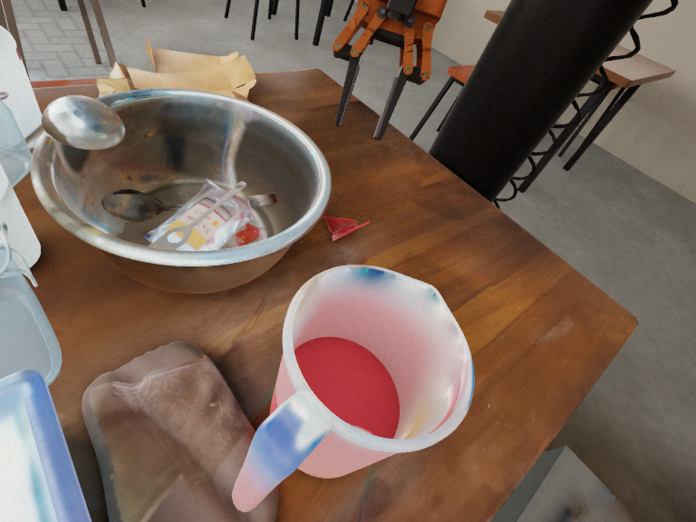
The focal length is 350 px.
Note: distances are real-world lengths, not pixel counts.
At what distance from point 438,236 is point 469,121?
0.734 feet

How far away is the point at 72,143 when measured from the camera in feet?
0.899

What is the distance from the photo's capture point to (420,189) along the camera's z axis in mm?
581

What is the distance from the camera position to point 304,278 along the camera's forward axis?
390 millimetres

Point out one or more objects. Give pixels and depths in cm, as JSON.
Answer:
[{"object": "red sachet", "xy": [343, 228], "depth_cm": 43.5}, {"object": "steel ladle", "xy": [70, 120], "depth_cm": 27.0}, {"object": "steel spoon", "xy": [112, 203], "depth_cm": 35.0}]

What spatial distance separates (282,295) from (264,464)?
0.221 m

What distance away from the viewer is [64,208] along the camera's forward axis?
229mm

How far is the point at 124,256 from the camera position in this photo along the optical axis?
8.80 inches

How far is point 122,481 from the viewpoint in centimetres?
20.7

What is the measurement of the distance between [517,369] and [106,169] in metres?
0.484

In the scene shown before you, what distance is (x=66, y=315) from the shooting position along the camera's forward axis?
0.280 meters

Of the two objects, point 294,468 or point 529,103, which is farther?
point 529,103

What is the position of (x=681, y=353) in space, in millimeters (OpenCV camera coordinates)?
(1271, 361, 1548)

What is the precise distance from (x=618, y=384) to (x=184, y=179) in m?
1.530

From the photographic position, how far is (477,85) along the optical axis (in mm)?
586

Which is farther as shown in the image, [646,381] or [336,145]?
[646,381]

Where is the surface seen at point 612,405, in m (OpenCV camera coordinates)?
(0.839, 0.468, 1.262)

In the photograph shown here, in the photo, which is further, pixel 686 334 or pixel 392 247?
pixel 686 334
